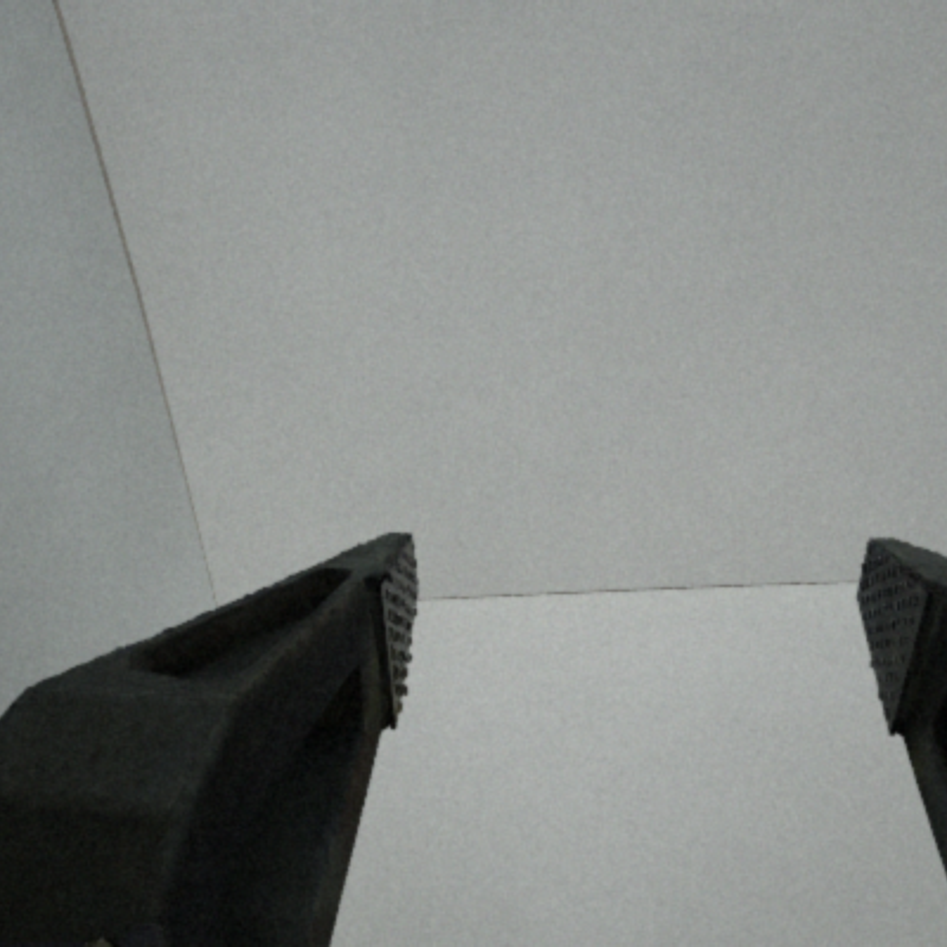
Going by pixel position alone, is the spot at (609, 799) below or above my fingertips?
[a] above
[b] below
b
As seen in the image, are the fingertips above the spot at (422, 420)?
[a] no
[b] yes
a
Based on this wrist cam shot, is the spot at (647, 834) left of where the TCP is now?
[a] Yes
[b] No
b
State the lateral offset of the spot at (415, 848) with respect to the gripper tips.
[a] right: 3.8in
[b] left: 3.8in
b
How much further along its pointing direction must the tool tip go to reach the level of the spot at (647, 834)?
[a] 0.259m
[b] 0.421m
a
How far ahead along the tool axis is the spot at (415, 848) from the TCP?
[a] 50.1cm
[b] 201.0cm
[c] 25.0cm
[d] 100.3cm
c
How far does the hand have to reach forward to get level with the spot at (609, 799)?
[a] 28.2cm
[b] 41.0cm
a
